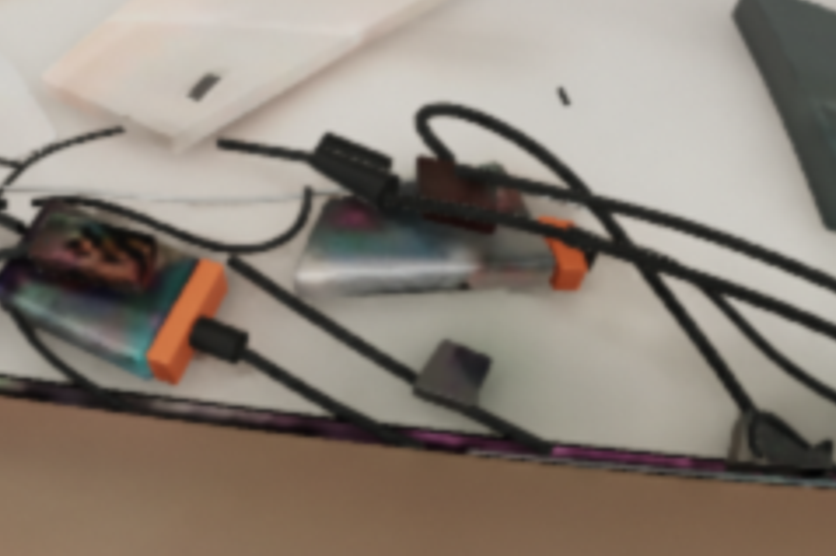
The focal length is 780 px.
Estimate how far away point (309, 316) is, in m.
0.291
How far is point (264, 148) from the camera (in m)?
0.315
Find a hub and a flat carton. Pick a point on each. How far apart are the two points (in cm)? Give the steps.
Hub: pixel (124, 278), depth ≈ 27.1 cm
Flat carton: pixel (222, 40), depth ≈ 35.9 cm
Offset in the image plane ≈ 13.0 cm
Depth offset = 35.9 − 27.1 = 8.8 cm
Distance = √(offset in the image plane² + depth offset²) = √(13.0² + 8.8²) = 15.7 cm
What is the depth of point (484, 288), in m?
0.301
